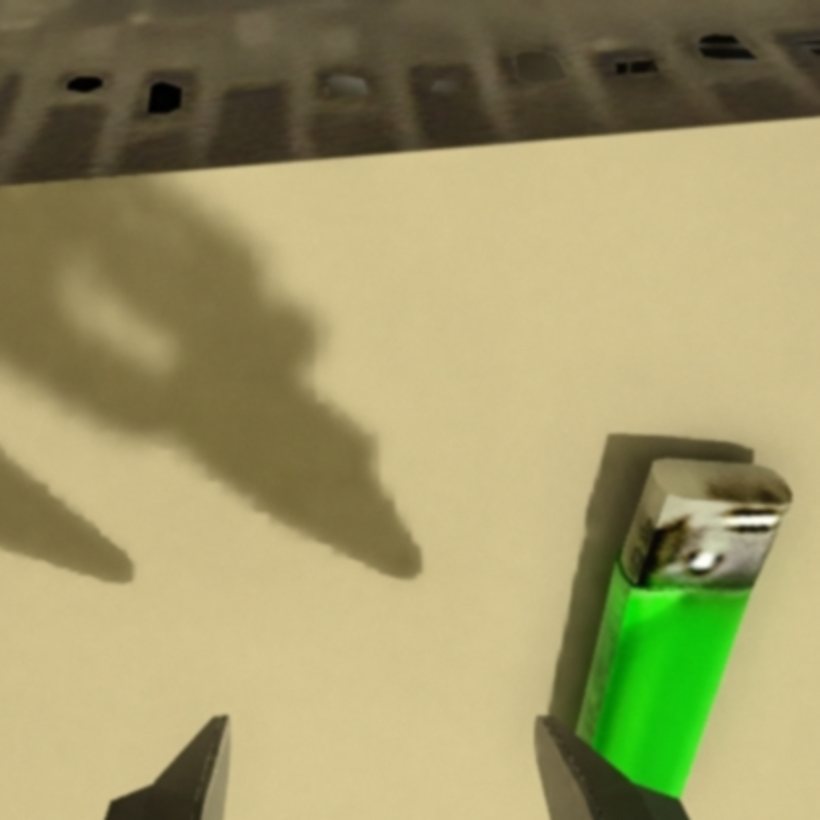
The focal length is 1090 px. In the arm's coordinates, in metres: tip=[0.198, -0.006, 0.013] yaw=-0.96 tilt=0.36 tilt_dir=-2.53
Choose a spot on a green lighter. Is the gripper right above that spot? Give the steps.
Green lighter: pixel (629, 716)
Going straight down, the gripper lands at: (376, 601)
Error right in the picture ≈ 0.048 m
Error up in the picture ≈ -0.019 m
Picture right, in the arm's axes = (cos(yaw), sin(yaw)) = (cos(-0.96), sin(-0.96)) = (0.574, -0.819)
Picture up, in the arm's axes = (-sin(yaw), cos(yaw)) = (0.819, 0.574)
Move = error right · picture right + error up · picture up = 0.048 · (0.574, -0.819) + (-0.019) · (0.819, 0.574) = (0.012, -0.050) m
New position = tip + move = (0.198, -0.006) + (0.012, -0.050) = (0.210, -0.056) m
Distance to move = √(0.012² + (-0.050)²) = 0.051 m
Lined up (within 0.02 m)? 0.051 ≥ 0.02, so no
